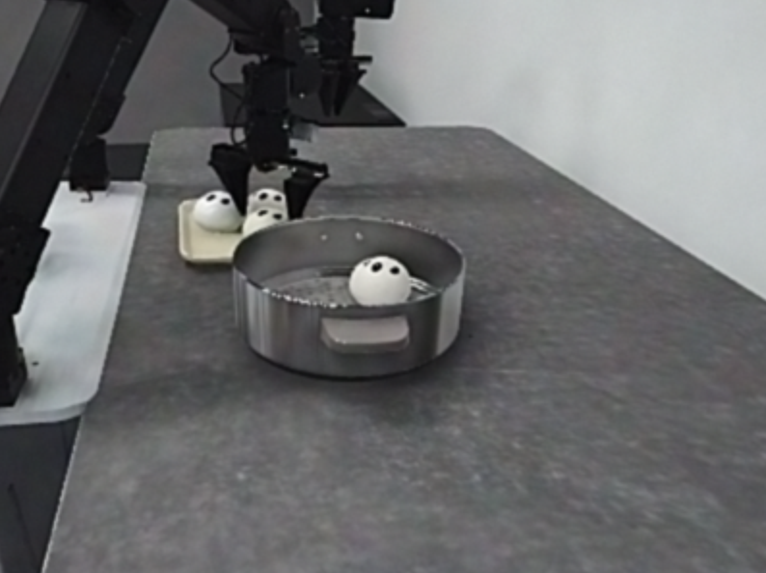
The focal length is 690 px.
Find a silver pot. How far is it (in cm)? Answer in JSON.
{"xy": [315, 313], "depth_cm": 61.3}
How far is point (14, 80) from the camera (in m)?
0.572
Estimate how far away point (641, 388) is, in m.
0.661
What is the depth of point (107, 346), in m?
0.690
